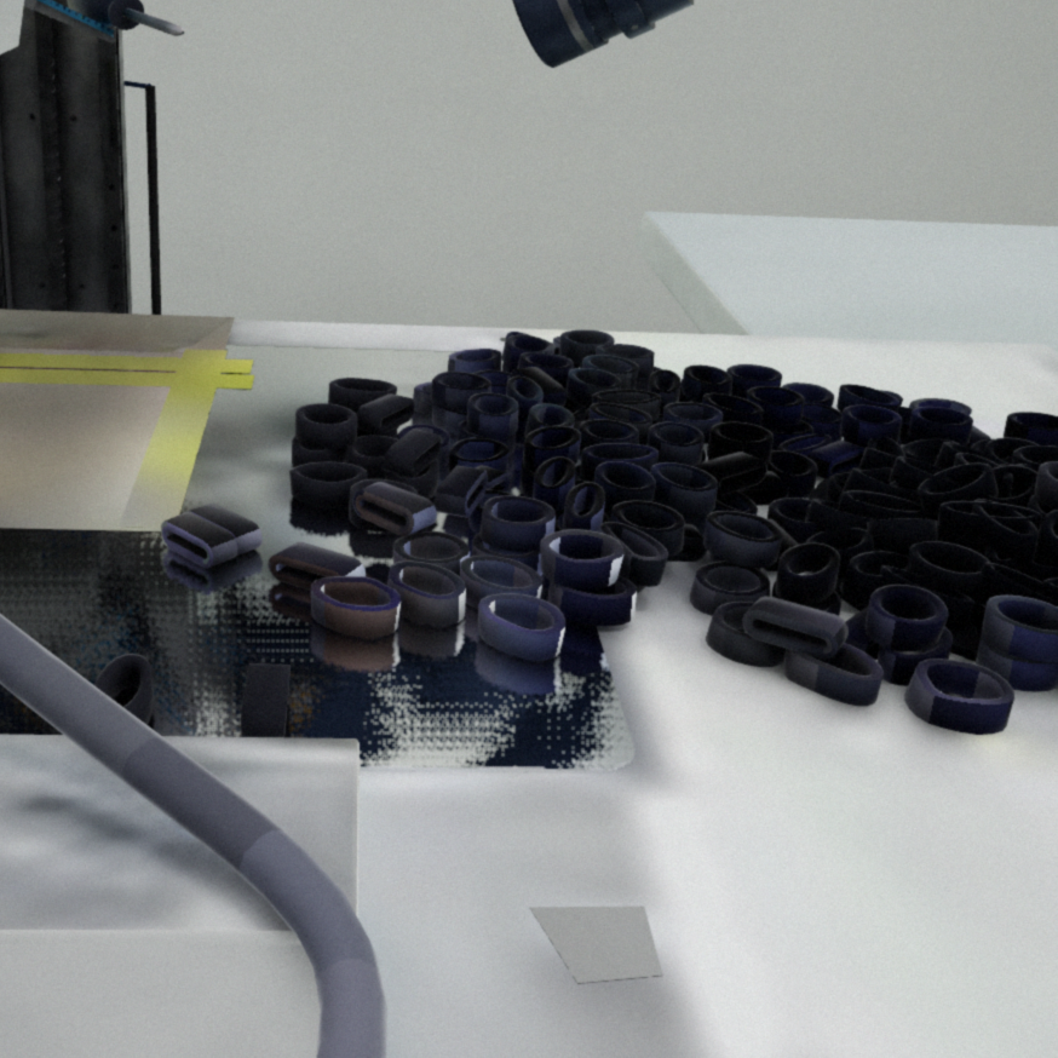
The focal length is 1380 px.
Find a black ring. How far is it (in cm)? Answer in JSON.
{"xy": [488, 415], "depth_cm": 72.0}
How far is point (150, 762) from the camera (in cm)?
28.6
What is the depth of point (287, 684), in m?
0.49
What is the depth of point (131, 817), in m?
0.30
